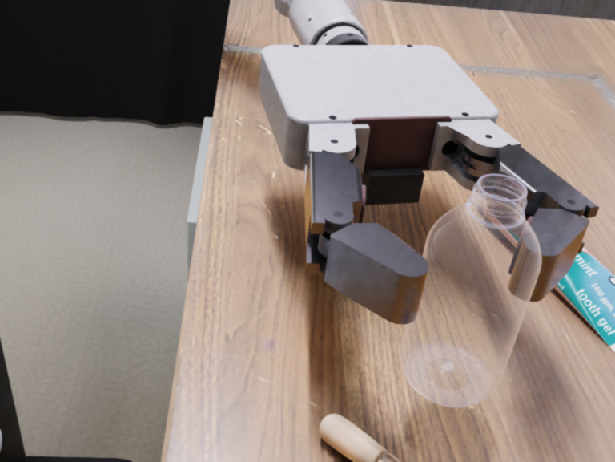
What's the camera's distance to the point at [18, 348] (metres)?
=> 1.61
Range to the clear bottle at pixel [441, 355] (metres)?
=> 0.39
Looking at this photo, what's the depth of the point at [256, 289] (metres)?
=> 0.53
